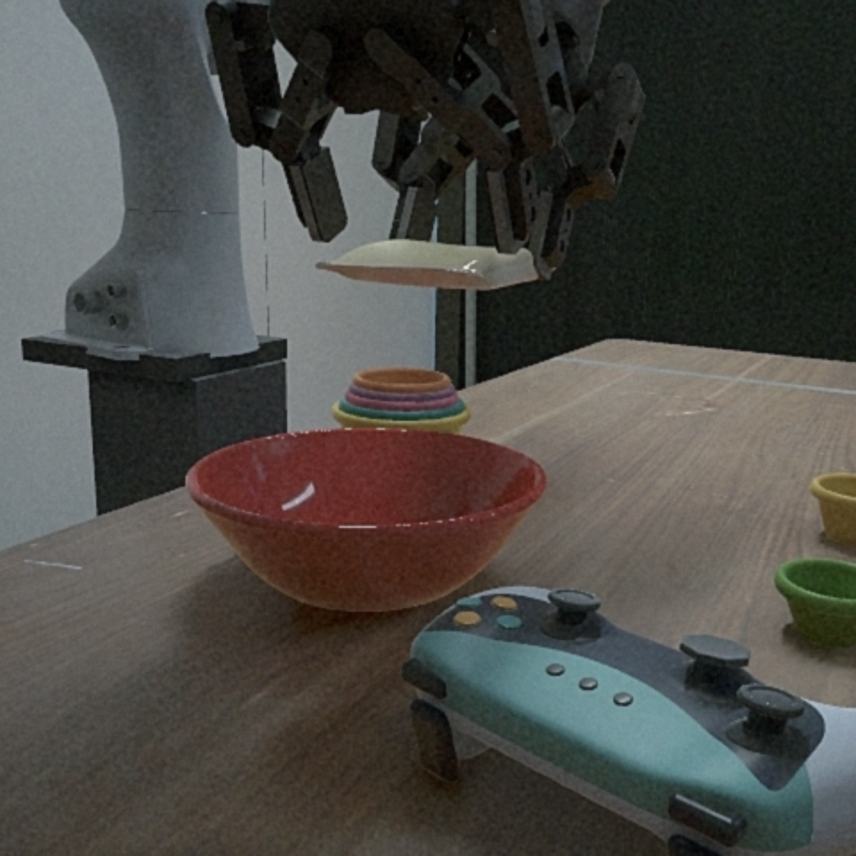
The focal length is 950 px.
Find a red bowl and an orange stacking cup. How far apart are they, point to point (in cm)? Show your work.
Red bowl: at (460, 502), depth ≈ 49.5 cm
Orange stacking cup: at (396, 375), depth ≈ 61.8 cm
Offset in the image plane ≈ 8.8 cm
Depth offset = 61.8 - 49.5 = 12.3 cm
Total distance = √(offset in the image plane² + depth offset²) = √(8.8² + 12.3²) = 15.1 cm
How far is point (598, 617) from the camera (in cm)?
30.6
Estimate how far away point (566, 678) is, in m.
0.28
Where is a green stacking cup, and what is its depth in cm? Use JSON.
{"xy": [853, 596], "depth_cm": 42.5}
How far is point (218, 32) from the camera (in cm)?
37.8
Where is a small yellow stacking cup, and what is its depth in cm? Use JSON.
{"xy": [846, 509], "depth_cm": 51.4}
